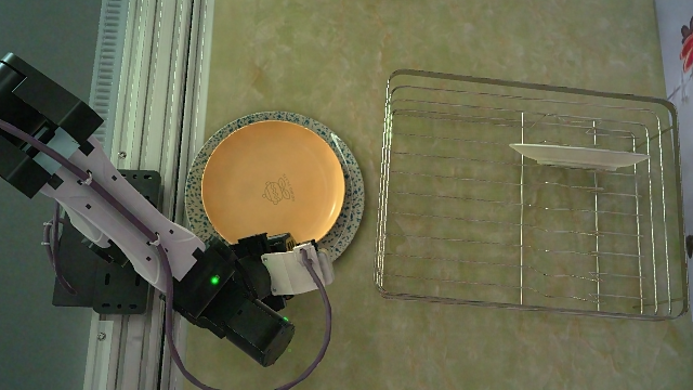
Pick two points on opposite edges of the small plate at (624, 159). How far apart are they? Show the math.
Real size ≈ 14.9 cm
Edges: (518, 152), (636, 162)
Size in pixels = √((636 − 518)² + (162 − 152)²) = 118 px
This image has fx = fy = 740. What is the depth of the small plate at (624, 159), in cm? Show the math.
Depth = focal length × real size / size in pixels = 740 × 14.9 / 118 = 93.4 cm
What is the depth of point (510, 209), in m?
1.072
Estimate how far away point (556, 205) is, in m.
1.078
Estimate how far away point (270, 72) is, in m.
1.112
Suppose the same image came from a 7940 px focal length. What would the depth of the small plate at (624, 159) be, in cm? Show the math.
Depth = focal length × real size / size in pixels = 7940 × 14.9 / 118 = 1002.6 cm
